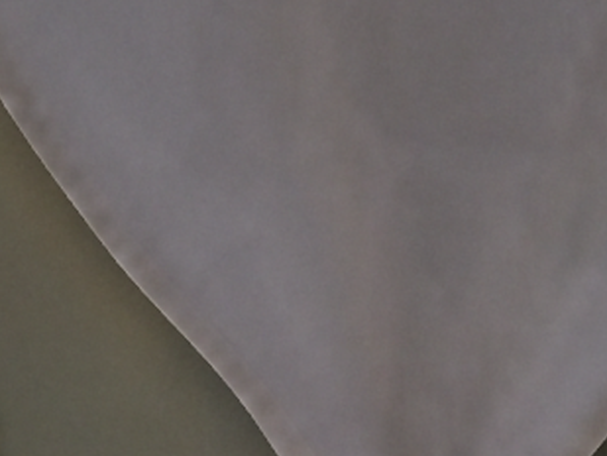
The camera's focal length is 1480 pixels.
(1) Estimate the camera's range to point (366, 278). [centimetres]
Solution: 8.4 centimetres
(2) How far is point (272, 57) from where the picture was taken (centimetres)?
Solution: 7.1 centimetres
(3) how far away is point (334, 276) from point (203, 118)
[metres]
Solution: 0.016 metres
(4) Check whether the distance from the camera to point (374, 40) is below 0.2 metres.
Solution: yes
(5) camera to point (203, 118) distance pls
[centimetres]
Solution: 7.0 centimetres
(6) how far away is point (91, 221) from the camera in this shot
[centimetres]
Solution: 6.8 centimetres
